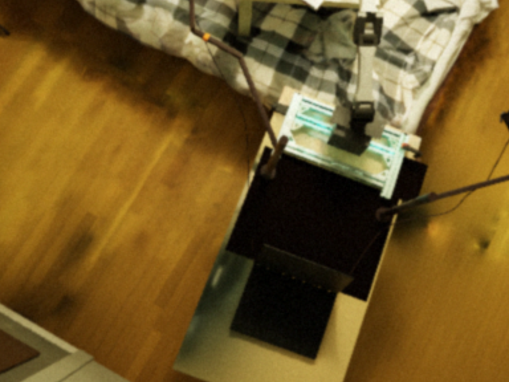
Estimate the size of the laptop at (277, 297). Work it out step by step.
Physical size ≈ 34.0 cm
Endpoints: (245, 285), (329, 317)
Apparent size = √((329 − 245)² + (317 − 285)²) = 90 px
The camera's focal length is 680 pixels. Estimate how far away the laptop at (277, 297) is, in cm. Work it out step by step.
Distance from the camera = focal length × physical size / apparent size = 680 × 34.0 / 90 = 256.9 cm
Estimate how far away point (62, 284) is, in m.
3.268
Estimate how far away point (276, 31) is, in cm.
303.2
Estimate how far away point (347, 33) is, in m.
3.061
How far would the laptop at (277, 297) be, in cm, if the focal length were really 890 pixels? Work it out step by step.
Distance from the camera = focal length × physical size / apparent size = 890 × 34.0 / 90 = 336.2 cm
